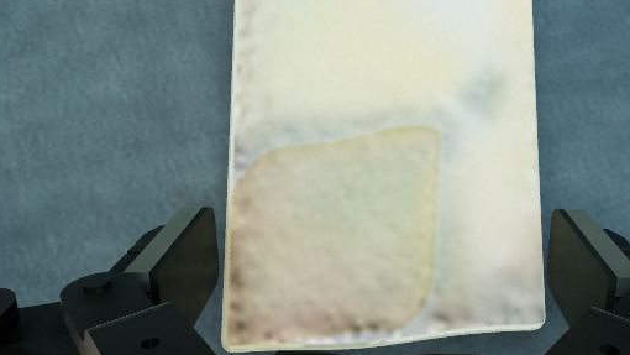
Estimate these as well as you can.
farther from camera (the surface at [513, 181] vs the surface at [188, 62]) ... surface at [188, 62]
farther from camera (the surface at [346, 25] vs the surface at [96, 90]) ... surface at [96, 90]
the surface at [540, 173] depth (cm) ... 18.3
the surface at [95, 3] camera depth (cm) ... 20.8
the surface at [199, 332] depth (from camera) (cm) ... 19.0
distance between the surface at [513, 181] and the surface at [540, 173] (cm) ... 4.5
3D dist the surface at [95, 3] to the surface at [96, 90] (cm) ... 3.2
